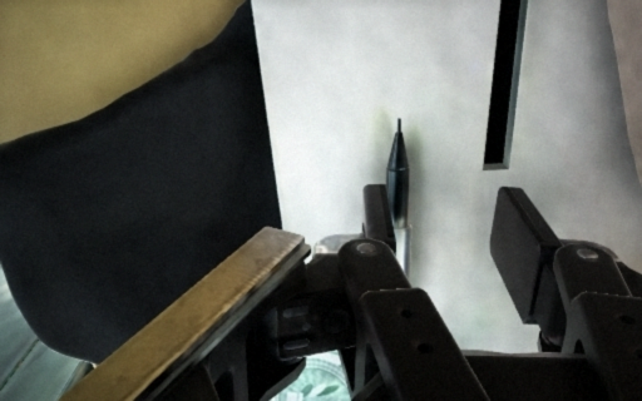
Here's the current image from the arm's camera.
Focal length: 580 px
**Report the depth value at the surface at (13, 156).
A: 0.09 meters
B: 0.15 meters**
B: 0.15 meters

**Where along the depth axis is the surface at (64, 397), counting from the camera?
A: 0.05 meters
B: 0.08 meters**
B: 0.08 meters

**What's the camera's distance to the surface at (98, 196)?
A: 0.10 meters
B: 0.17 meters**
B: 0.17 meters

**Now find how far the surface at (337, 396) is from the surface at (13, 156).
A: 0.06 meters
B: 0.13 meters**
B: 0.13 meters

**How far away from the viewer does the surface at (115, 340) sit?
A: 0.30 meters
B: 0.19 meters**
B: 0.19 meters

